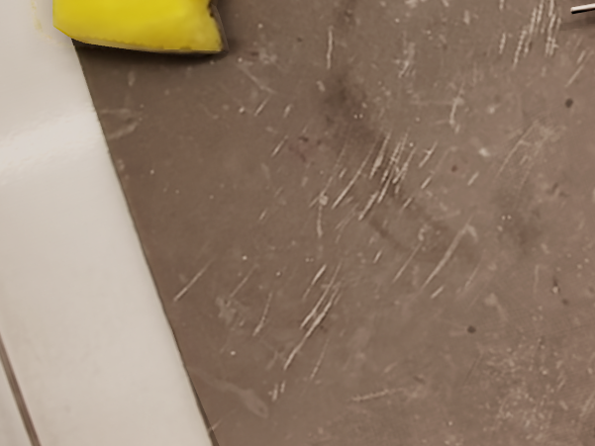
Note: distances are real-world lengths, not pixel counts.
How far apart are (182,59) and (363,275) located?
114 millimetres

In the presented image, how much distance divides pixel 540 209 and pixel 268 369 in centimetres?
12.5

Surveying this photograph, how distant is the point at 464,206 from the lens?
260 mm

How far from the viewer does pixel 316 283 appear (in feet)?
0.87

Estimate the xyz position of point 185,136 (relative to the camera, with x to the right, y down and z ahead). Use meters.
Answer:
(-0.046, -0.035, 0.269)

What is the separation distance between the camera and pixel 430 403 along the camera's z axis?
0.26 meters

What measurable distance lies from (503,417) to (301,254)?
0.10 metres

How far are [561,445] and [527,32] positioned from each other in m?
0.16

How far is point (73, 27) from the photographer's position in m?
0.26

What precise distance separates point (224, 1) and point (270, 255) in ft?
0.34

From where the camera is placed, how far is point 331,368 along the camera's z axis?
26.7 centimetres

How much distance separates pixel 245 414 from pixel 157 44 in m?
0.15

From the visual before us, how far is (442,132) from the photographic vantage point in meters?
0.26

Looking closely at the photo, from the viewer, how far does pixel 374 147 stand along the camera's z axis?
262mm

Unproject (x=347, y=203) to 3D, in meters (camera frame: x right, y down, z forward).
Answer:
(0.020, -0.008, 0.264)

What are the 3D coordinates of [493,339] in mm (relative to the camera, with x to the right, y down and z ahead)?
(77, 46, 260)

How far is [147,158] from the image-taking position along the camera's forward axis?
271 mm

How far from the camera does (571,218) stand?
25.6cm
